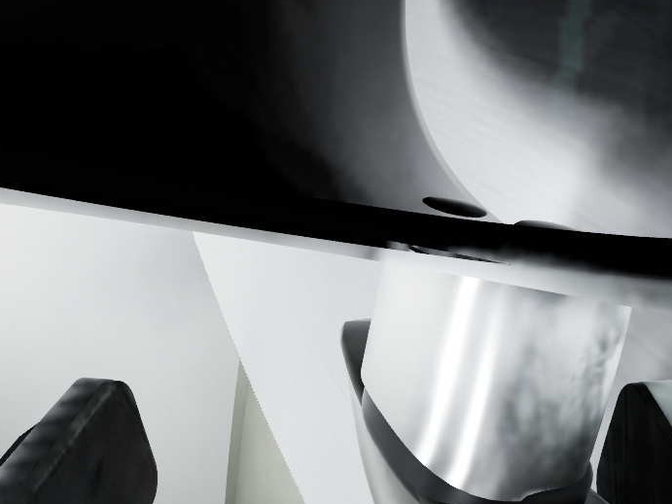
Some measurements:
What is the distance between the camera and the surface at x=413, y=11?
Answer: ~16.4 centimeters
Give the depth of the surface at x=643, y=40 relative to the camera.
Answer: ~8.8 centimeters
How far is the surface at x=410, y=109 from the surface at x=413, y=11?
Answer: ~6.6 centimeters
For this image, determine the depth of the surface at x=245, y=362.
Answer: ~32.6 centimeters
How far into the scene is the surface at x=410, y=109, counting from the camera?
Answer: ~12.1 centimeters
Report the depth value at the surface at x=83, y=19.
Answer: ~9.9 centimeters
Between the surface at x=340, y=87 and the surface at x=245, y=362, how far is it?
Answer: ~24.2 centimeters
